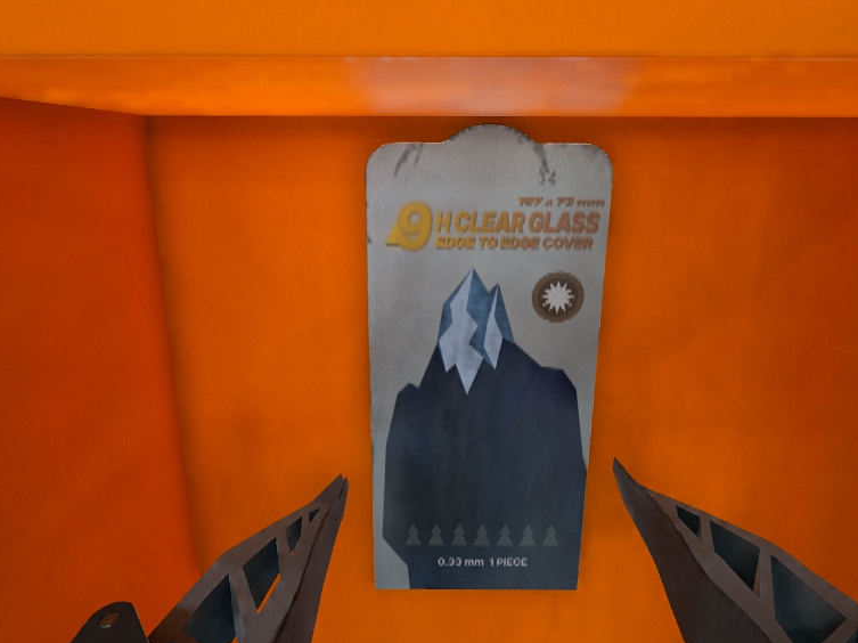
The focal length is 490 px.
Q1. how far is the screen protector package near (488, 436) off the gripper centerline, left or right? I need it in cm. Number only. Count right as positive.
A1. +0.5

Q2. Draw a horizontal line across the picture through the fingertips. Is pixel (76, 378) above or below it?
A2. Above

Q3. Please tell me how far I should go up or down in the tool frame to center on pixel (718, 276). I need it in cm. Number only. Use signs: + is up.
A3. +5.3

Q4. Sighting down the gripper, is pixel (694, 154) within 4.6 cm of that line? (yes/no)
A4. No

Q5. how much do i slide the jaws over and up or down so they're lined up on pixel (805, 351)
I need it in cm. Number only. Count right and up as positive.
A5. +10.9, +2.7

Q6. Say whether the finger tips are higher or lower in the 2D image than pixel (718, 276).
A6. Lower

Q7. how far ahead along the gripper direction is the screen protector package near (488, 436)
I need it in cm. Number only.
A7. 2.3

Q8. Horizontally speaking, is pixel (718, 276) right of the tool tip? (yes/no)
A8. Yes

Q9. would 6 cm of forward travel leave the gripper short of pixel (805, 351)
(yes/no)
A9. No

